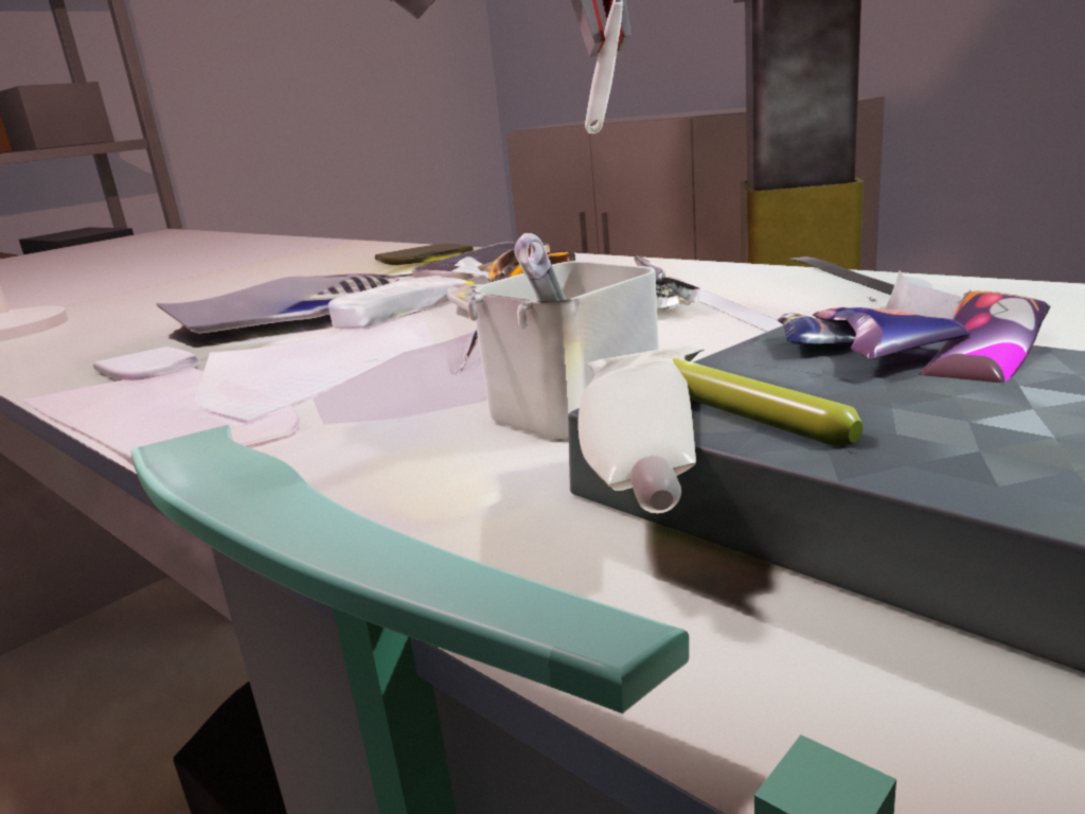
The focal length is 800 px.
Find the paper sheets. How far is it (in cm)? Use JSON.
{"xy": [315, 360], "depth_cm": 64.0}
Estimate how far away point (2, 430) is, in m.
1.10
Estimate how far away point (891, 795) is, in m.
0.17
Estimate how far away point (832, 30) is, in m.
0.94
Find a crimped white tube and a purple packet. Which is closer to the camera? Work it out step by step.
Crimped white tube: pixel (646, 412), depth: about 32.8 cm
Purple packet: pixel (1003, 344), depth: about 37.5 cm
Compare the depths: 32.8 < 37.5
Closer to the camera: crimped white tube
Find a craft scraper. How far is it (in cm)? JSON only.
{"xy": [612, 32], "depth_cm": 50.9}
